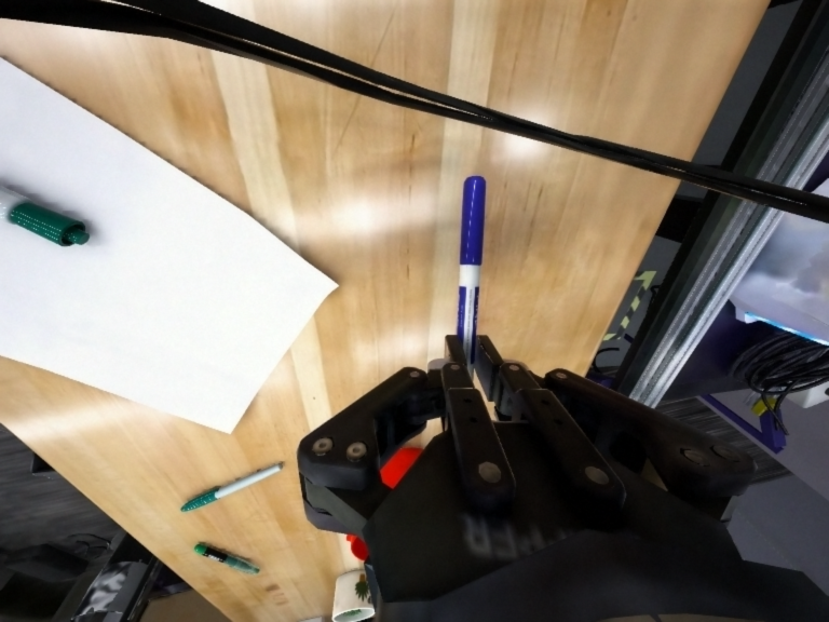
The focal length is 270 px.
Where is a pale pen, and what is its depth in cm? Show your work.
Location: (247, 481)
Endpoints: (214, 495), (282, 465)
Size in pixels = √((282 − 214)² + (495 − 465)²) = 74 px
True size ≈ 9.1 cm
Distance = focal length × true size ÷ size in pixels = 270 × 9.1 ÷ 74 = 33.2 cm
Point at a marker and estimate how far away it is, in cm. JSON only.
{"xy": [466, 279], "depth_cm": 15.2}
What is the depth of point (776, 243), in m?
0.290
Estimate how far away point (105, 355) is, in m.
0.221
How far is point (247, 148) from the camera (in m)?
0.168
